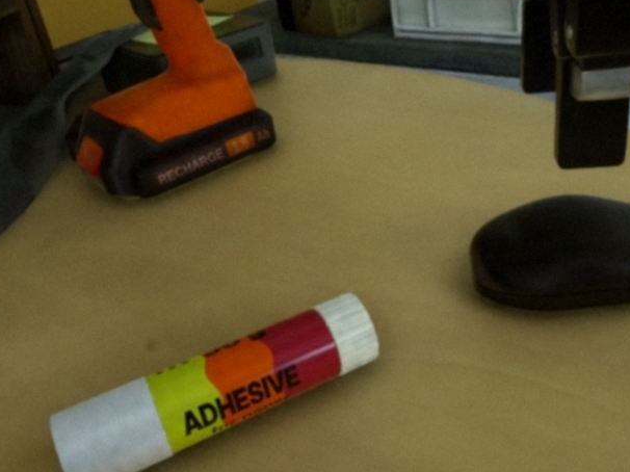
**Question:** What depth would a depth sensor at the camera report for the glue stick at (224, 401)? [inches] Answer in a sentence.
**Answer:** The glue stick at (224, 401) sits about 9.4 in away.

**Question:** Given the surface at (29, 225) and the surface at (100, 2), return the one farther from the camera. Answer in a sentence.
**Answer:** My answer is the surface at (100, 2).

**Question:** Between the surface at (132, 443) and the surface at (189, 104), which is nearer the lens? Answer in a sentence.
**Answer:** The surface at (132, 443) is the nearer one.

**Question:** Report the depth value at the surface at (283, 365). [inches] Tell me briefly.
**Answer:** Close to 9.6 in.

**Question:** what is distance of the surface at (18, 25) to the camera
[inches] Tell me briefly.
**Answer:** Close to 22.7 in.

